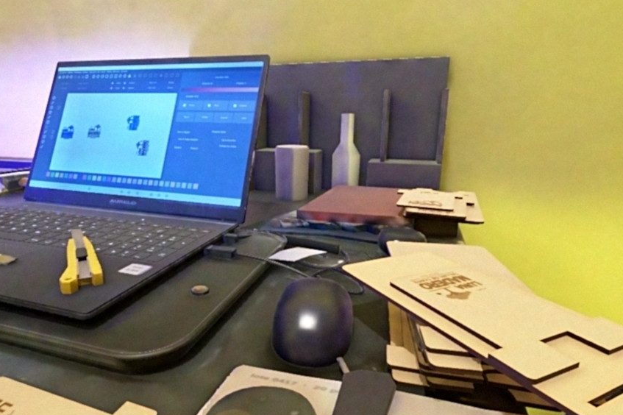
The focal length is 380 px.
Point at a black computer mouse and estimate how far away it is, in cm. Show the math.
Pixel: (325, 304)
Edge pixels: (272, 319), (353, 323)
Span in the image = sqrt((353 - 272)^2 + (323 - 319)^2) = 81 px
Real span: about 5.5 cm
Depth = focal length * real span / span in the image = 380 * 5.5 / 81 = 25.8 cm
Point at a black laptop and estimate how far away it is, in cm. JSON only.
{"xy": [154, 201], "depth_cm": 51.0}
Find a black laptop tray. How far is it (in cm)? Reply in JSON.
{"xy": [165, 319], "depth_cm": 26.6}
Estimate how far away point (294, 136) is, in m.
0.820
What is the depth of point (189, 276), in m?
0.339
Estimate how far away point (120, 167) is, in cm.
53.6
